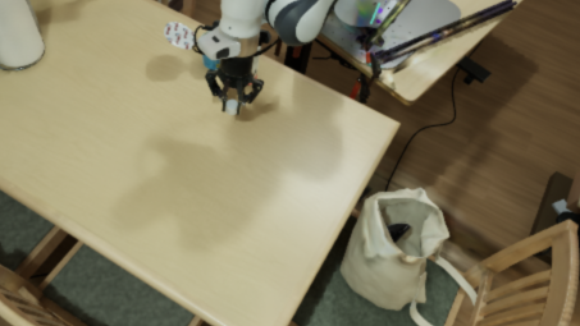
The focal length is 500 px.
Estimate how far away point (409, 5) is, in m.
1.700
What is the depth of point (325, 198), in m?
1.275
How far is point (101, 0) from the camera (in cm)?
157.6
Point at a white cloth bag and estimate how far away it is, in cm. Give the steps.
Pixel: (382, 278)
Edge pixels: (392, 309), (444, 218)
Size in pixels = √((444 − 392)² + (309 − 218)²) = 105 px
Physical size ≈ 30.9 cm
Distance = focal length × physical size / size in pixels = 500 × 30.9 / 105 = 147.1 cm
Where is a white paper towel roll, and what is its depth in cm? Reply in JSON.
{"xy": [1, 22], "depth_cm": 125.6}
